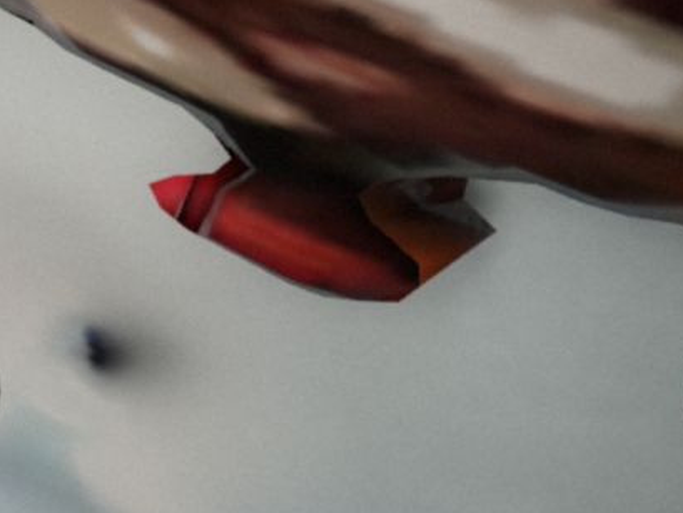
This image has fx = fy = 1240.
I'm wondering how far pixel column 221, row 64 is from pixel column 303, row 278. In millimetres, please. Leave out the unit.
60
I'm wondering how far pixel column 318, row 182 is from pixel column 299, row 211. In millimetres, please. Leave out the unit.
8
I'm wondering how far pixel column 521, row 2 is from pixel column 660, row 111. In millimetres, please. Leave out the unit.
37
